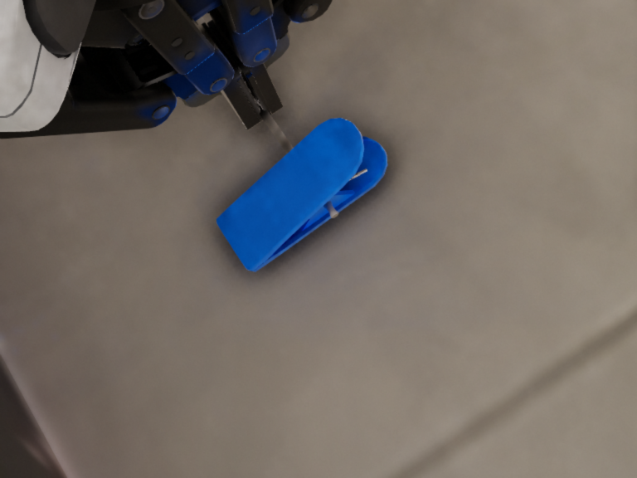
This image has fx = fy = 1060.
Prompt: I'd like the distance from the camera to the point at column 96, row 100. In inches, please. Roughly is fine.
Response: About 11 inches.

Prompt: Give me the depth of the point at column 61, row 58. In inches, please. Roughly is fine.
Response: About 6 inches.

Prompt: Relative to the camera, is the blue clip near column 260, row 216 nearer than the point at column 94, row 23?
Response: No.

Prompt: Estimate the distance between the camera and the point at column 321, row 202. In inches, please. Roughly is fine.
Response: About 13 inches.

